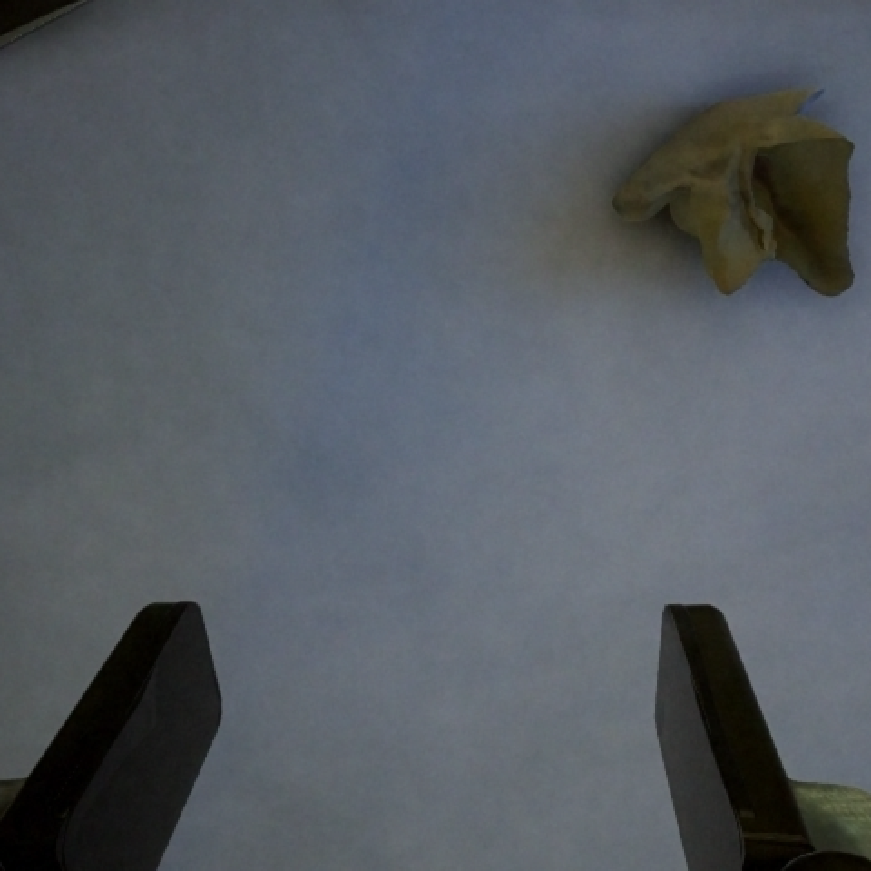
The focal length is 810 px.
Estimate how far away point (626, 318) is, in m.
0.214
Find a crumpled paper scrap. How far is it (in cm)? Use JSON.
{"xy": [757, 149], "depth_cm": 18.6}
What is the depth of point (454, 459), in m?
0.219
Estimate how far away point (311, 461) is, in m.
0.213
